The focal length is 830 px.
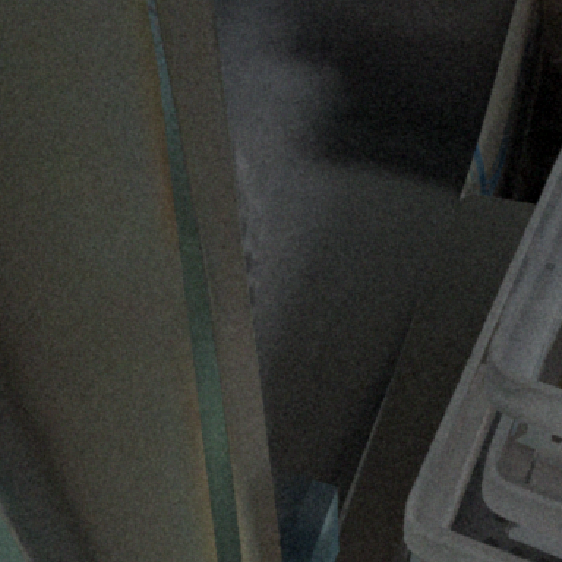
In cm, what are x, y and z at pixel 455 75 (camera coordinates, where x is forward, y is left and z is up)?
(64.3, -13.8, 16.3)

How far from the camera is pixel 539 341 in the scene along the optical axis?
13.78 inches

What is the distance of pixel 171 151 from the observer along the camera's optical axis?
0.732 feet

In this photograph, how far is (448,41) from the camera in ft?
1.908

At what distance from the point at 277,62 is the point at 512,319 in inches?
6.00

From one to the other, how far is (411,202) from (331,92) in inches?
10.45

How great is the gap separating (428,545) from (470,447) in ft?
0.205

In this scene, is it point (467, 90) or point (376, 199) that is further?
point (467, 90)

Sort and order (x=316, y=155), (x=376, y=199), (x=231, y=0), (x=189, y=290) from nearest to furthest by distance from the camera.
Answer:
1. (x=231, y=0)
2. (x=189, y=290)
3. (x=316, y=155)
4. (x=376, y=199)

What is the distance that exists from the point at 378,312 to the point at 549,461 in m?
0.228

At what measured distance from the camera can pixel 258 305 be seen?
314mm

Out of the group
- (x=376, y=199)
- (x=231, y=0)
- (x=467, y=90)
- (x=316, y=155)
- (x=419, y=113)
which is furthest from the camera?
(x=467, y=90)

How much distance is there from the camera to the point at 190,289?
0.260m

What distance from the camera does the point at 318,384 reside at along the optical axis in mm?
459

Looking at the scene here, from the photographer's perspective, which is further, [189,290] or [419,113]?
[419,113]

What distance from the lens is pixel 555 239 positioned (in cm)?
39.5

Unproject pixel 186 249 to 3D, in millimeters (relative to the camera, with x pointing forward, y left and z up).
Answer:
(248, 27, 9)

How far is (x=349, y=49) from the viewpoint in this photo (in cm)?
35.5

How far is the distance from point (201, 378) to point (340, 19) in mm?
154

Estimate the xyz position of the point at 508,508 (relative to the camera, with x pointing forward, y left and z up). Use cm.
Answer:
(35.1, -9.7, -9.7)

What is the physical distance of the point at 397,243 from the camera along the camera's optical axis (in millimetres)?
585

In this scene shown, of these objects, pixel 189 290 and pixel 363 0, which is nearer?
pixel 189 290

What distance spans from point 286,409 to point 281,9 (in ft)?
0.647
